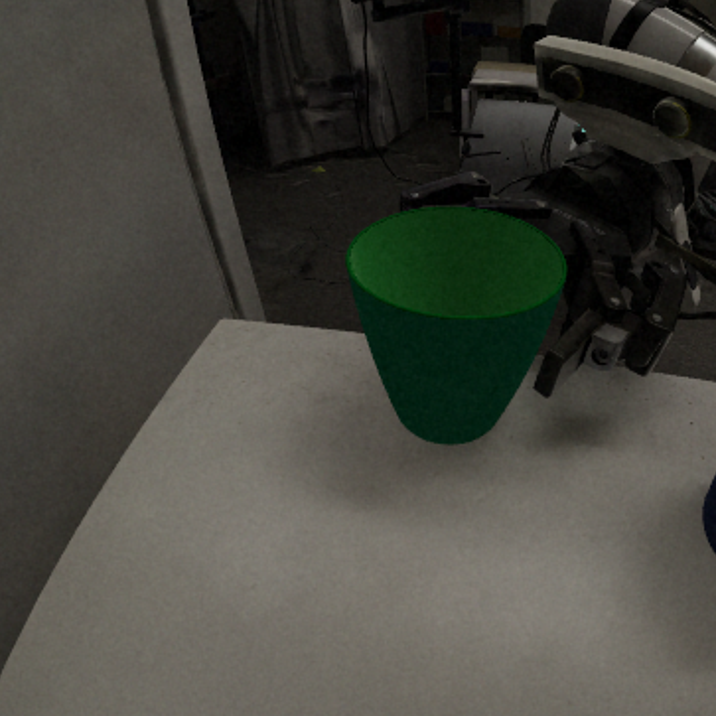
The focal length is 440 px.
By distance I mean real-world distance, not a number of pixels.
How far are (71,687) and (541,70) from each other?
385 millimetres

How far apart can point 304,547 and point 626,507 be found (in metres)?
0.131

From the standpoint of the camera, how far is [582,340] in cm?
14.0

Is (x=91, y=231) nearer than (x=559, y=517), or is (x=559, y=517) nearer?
(x=559, y=517)

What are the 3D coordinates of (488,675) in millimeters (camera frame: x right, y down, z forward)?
(43, 104, 112)

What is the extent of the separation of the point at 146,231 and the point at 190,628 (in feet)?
0.851

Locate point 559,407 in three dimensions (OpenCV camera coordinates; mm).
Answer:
(95, 23, 191)

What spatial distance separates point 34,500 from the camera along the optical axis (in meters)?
0.203

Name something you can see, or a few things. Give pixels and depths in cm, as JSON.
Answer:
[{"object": "green cup", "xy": [429, 302], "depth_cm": 19.9}]

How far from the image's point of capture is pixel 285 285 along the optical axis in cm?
191.6

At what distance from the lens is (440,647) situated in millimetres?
121

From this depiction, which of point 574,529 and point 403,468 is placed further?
point 403,468

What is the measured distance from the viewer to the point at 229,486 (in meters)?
0.178

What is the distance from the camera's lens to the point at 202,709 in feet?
0.355

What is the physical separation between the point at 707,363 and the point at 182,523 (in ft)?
5.998

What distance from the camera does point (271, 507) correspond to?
6.63 inches

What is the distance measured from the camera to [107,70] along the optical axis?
20.5 centimetres

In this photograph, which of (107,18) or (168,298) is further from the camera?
(168,298)
